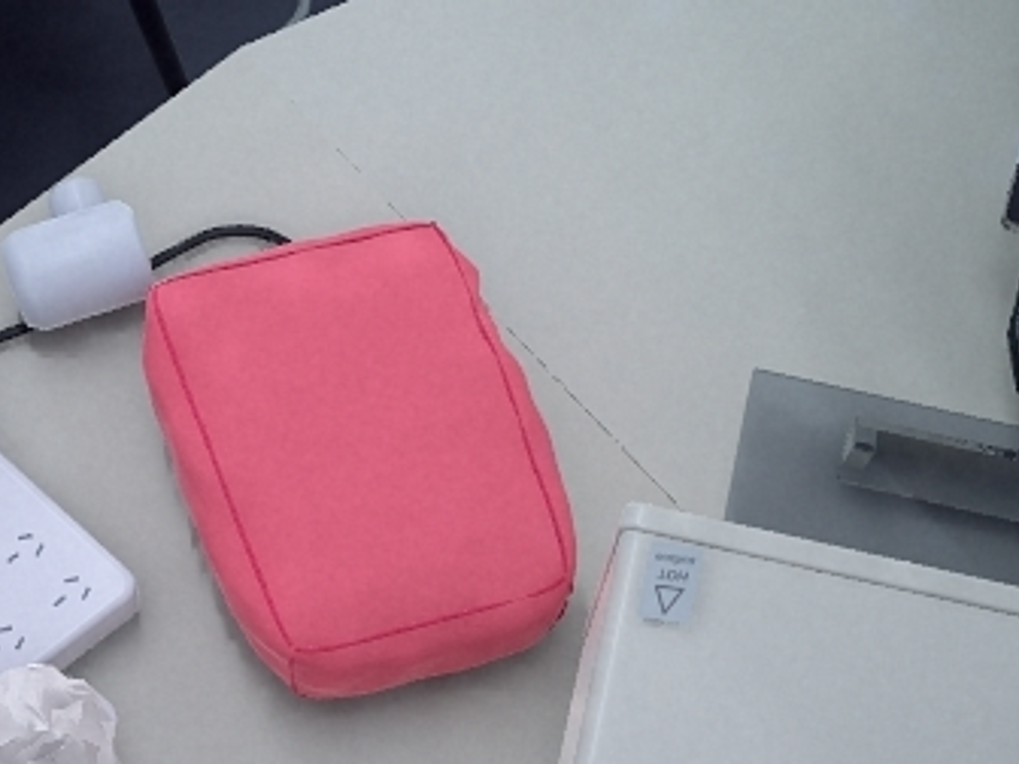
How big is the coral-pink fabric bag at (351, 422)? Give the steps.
Physical size ≈ 22.1 cm
Edges: (289, 242), (439, 675)
Size in pixels = √((439 - 289)² + (675 - 242)²) = 458 px
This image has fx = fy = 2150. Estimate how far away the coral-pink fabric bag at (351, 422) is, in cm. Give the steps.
Depth = focal length · physical size / size in pixels = 2150 · 22.1 / 458 = 103.7 cm
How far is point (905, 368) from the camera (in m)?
1.093
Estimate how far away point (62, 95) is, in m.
2.001
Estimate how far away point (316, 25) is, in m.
1.150
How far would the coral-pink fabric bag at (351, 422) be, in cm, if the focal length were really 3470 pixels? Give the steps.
Depth = focal length · physical size / size in pixels = 3470 · 22.1 / 458 = 167.4 cm
